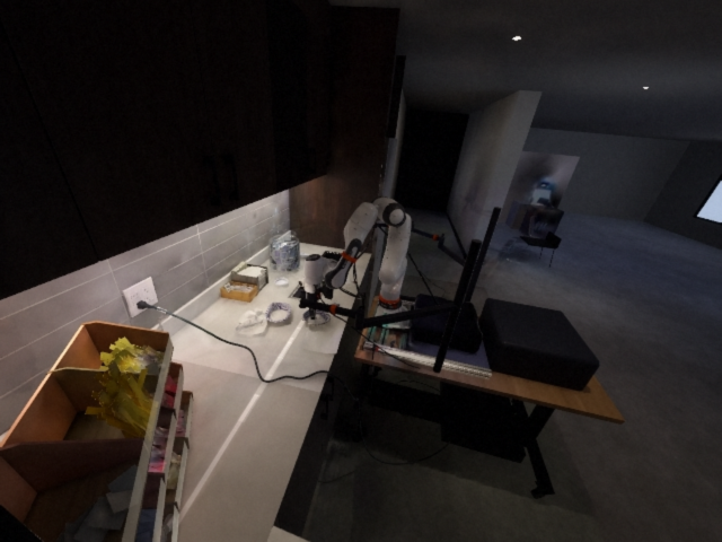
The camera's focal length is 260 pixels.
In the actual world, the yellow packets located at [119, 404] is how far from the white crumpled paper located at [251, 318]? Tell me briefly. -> Straight line: 0.79m.
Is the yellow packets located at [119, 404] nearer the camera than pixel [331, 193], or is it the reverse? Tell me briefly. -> The yellow packets located at [119, 404], it seems.
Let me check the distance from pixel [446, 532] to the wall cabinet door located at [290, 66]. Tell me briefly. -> approx 2.43m
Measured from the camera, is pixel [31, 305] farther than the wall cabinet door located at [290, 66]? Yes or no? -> no
